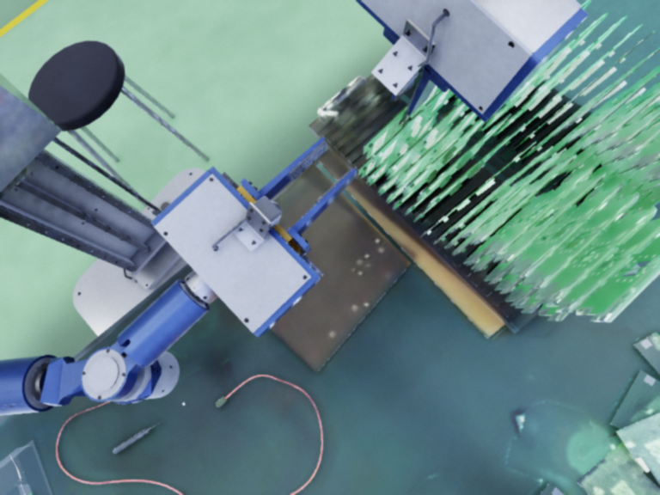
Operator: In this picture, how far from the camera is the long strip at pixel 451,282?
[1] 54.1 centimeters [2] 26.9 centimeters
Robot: [1] 54.1 centimeters
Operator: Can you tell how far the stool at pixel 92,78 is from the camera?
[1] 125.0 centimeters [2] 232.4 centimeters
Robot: [1] 125.0 centimeters
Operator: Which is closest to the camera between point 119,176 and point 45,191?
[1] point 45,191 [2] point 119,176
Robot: [1] point 45,191
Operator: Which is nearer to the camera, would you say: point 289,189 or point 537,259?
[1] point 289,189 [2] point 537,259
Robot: [2] point 537,259
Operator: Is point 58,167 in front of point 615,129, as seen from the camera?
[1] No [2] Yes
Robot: [1] No
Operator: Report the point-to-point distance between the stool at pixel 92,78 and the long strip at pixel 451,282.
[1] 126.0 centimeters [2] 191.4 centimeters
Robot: [1] 126.0 centimeters
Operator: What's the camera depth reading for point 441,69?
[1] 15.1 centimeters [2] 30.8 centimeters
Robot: [2] 30.8 centimeters
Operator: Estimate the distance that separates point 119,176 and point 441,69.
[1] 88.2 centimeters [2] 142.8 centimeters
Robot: [2] 142.8 centimeters
